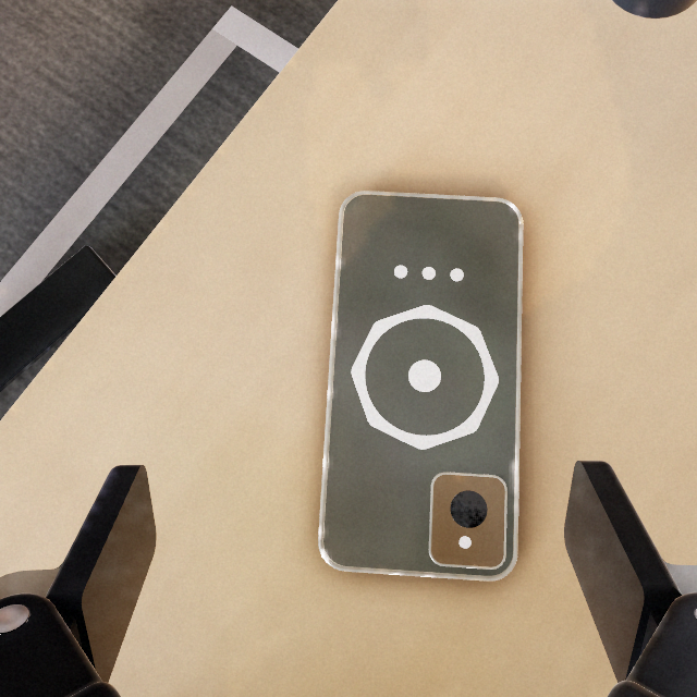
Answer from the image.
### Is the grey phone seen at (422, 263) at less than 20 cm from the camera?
no

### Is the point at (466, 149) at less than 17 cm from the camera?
no

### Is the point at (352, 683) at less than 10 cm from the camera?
no

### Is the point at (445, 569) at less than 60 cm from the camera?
yes

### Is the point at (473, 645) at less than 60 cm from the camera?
yes

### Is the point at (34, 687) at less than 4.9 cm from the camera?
no

